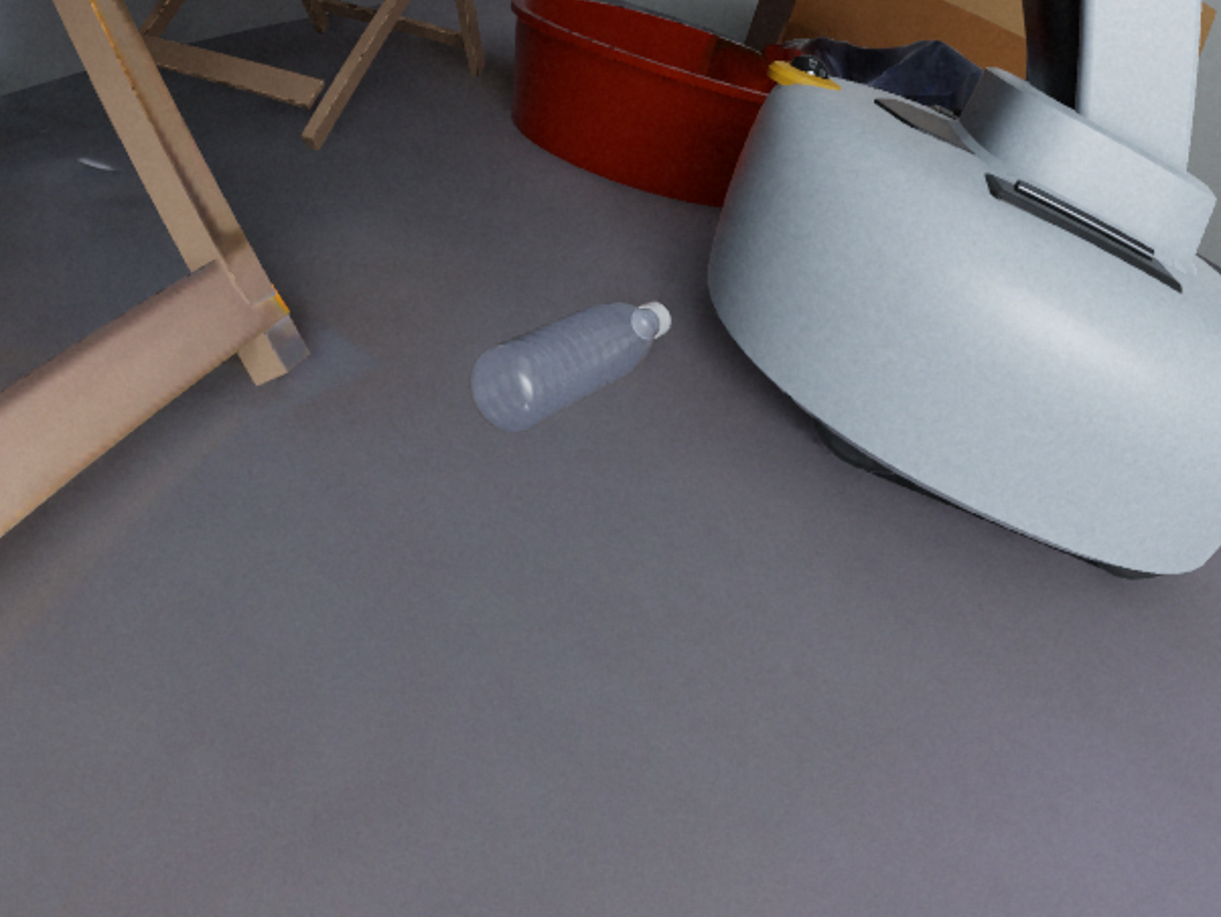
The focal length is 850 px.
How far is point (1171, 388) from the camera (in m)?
0.466
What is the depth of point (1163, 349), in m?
0.466
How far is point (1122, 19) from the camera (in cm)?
50.0
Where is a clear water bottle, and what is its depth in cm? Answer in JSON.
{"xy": [518, 376], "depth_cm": 56.8}
